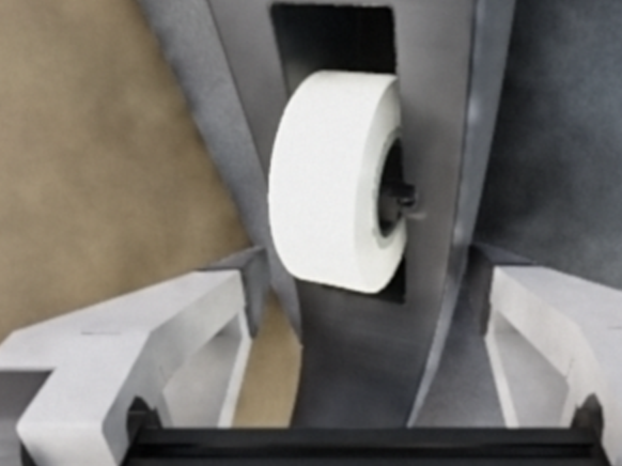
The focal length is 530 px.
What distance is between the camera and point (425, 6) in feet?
0.315

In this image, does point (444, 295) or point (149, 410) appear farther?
point (444, 295)

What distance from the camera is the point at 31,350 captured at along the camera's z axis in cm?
9.0

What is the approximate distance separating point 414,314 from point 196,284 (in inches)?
2.37

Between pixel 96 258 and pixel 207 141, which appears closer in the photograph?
pixel 96 258

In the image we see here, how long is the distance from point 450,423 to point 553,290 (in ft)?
0.386

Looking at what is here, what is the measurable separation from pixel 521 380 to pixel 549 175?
62 millimetres

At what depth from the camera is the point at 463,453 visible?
0.081 metres

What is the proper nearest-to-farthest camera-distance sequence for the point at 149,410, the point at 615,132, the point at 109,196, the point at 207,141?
the point at 149,410
the point at 615,132
the point at 109,196
the point at 207,141

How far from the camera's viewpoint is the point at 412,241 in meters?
0.133

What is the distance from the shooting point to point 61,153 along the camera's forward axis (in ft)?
0.499

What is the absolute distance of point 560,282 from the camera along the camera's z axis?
11.2cm

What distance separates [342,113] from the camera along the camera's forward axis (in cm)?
10.9

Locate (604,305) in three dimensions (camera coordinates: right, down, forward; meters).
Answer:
(0.055, 0.014, 0.094)

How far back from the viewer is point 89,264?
15.1 cm

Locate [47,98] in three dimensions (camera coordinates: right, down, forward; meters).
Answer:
(-0.069, -0.035, 0.153)

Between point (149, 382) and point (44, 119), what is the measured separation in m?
0.092
